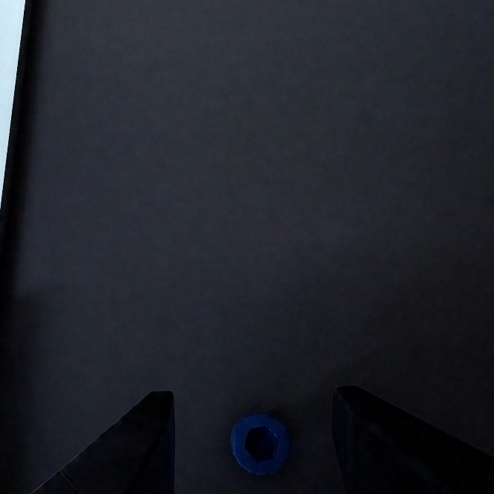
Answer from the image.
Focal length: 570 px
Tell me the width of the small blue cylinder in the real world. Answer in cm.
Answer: roughly 1.3 centimeters
